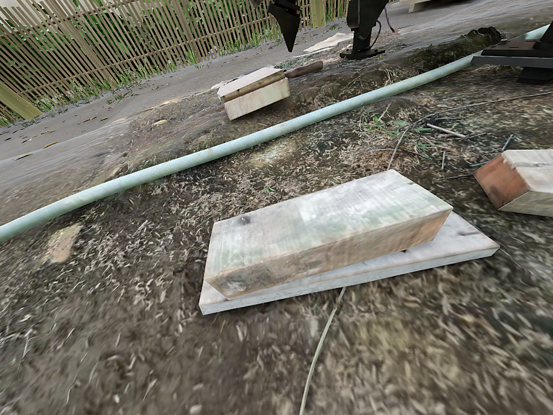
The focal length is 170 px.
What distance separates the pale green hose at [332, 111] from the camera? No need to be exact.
38 cm
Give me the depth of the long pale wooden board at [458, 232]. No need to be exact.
15 cm
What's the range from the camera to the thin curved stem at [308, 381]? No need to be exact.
12 cm
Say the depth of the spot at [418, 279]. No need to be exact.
15 cm
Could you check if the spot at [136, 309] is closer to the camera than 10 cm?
No
